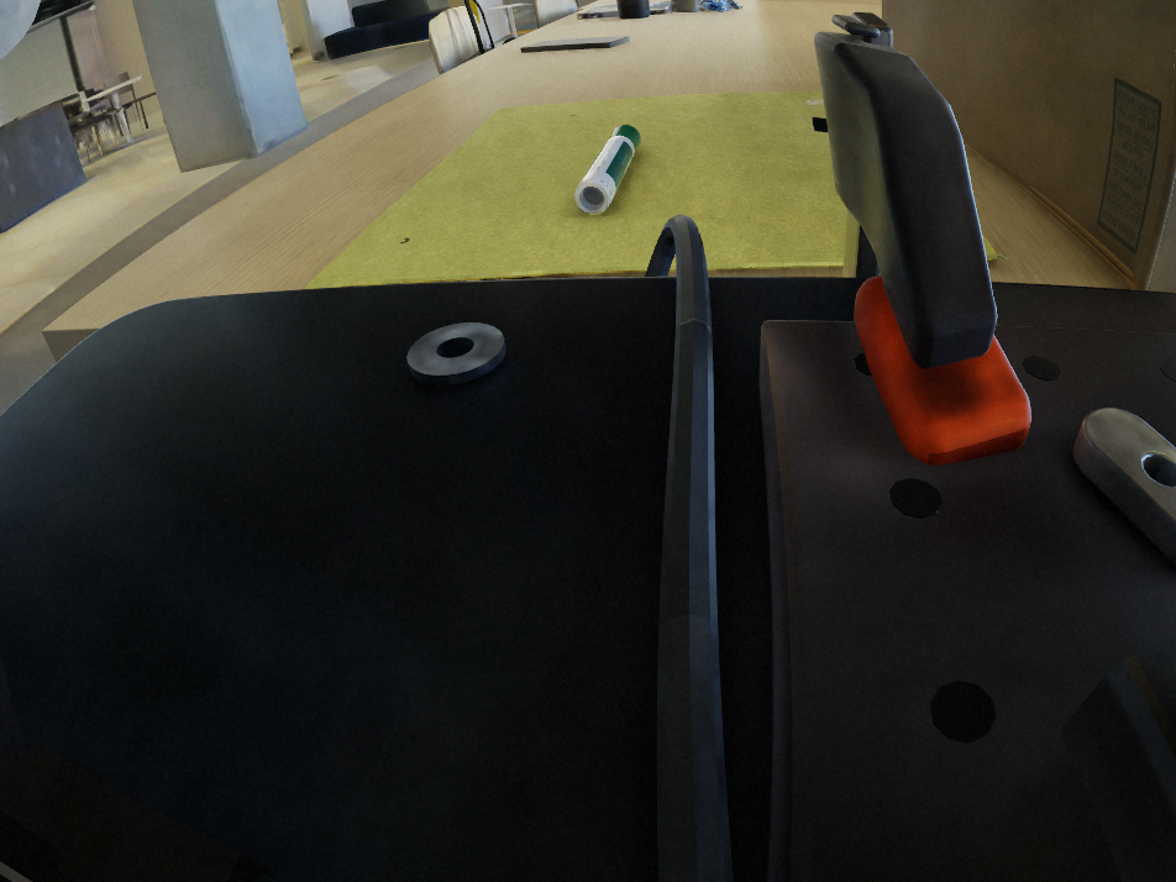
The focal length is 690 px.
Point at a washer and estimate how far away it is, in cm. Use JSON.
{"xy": [467, 367], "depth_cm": 11.7}
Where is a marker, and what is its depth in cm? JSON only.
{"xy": [603, 173], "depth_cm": 33.3}
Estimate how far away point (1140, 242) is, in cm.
21.8
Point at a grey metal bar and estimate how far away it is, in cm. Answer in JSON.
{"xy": [1129, 468], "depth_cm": 5.6}
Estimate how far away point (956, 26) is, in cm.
38.2
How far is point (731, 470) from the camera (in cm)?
9.2
